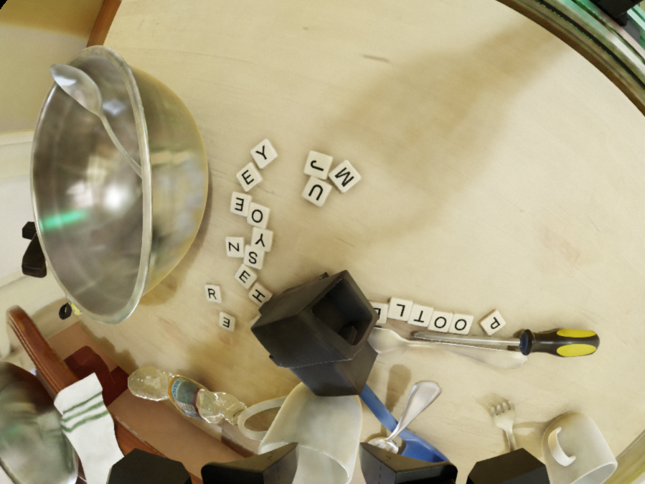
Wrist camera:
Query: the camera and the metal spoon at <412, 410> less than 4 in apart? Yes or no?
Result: No
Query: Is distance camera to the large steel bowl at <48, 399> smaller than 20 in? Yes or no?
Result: Yes
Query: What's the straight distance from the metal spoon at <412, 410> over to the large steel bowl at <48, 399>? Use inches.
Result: ~18.6 in
